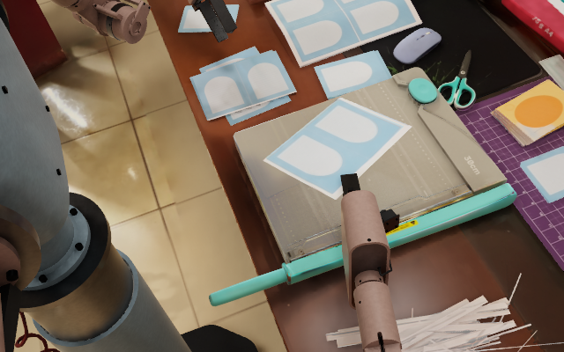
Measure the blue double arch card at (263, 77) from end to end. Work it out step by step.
Physical size ≈ 9.7 cm
Endpoints: (243, 84), (285, 70)
Size in pixels = √((285 - 243)² + (84 - 70)²) = 44 px
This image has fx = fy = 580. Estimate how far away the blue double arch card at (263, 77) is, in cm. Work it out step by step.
Depth = focal length · physical size / size in pixels = 580 · 9.7 / 44 = 127.9 cm
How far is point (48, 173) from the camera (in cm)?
61.0
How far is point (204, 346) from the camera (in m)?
1.672
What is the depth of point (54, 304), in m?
0.769
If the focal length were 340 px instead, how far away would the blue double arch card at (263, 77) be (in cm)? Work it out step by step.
Depth = focal length · physical size / size in pixels = 340 · 9.7 / 44 = 75.0 cm
